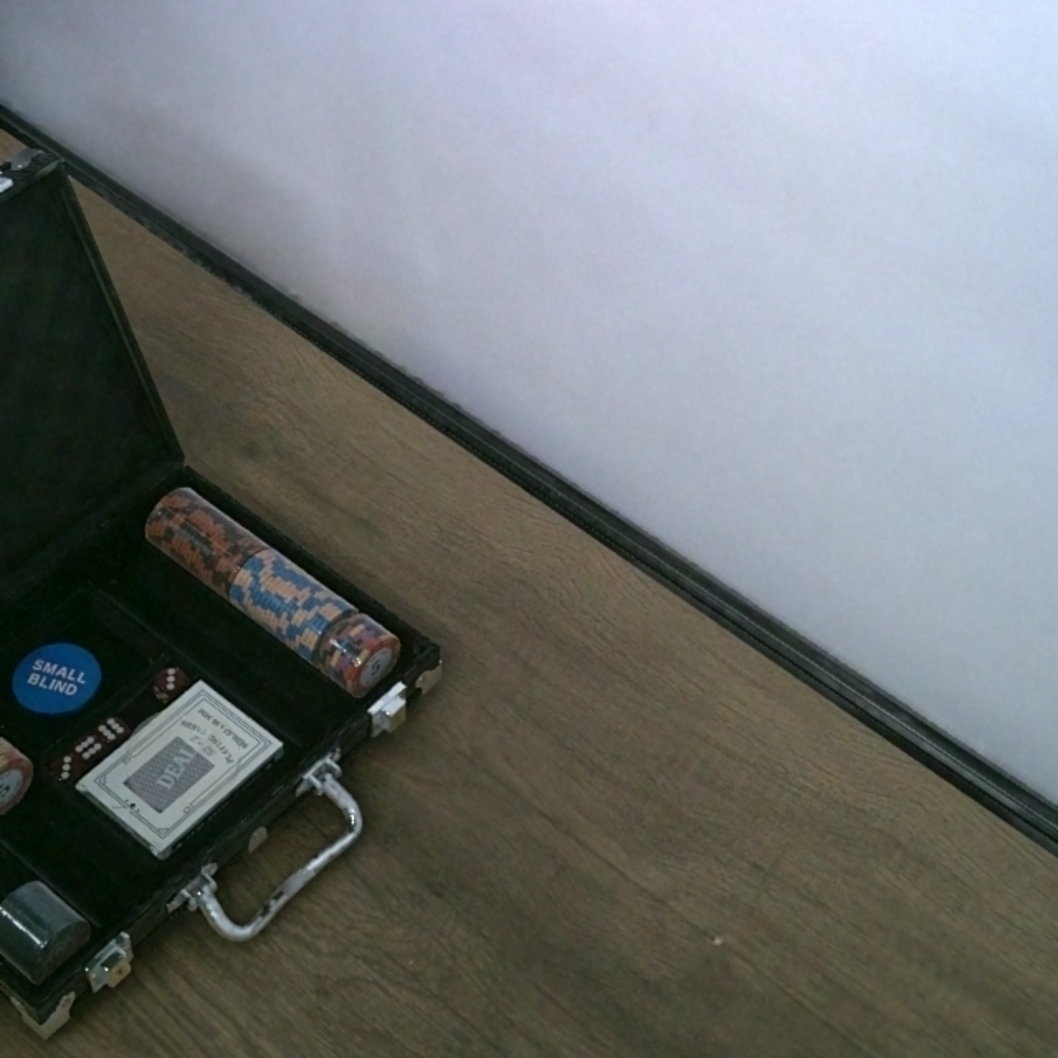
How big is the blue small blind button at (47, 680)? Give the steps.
Actual span ≈ 4.9 cm
Opposite edges: (13, 680), (100, 680)
Span in the image = 100 - 13 = 87 px
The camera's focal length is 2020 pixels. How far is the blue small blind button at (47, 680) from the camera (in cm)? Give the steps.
Distance = focal length × actual span / span in the image = 2020 × 4.9 / 87 = 113.8 cm
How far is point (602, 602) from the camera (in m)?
1.20
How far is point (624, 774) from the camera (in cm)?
112.1
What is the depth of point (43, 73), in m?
1.44
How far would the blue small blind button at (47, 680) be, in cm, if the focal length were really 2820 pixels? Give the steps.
Distance = focal length × actual span / span in the image = 2820 × 4.9 / 87 = 158.8 cm
